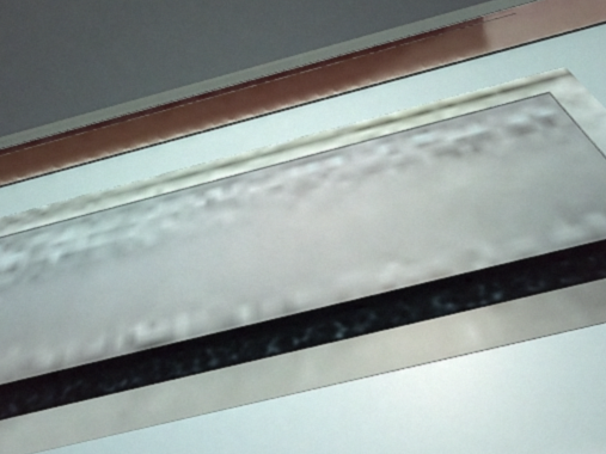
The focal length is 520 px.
Q1. Guess how far the cable hatch located at (115,301) is from the lens.
A1. Close to 20 cm.

Q2. What depth would a depth sensor at the camera report for point (298,356)?
A2. 17 cm.

Q3. What's the range from the camera to point (259,441)?
A3. 15 cm or so.

Q4. How far does the camera sit from point (477,270)?
A4. Roughly 18 cm from the viewpoint.

Q5. Tell me the distance from the viewpoint to point (115,181).
A5. About 25 cm from the camera.

Q6. is point (226,23) nearer to camera compared to point (509,234)
A6. No.

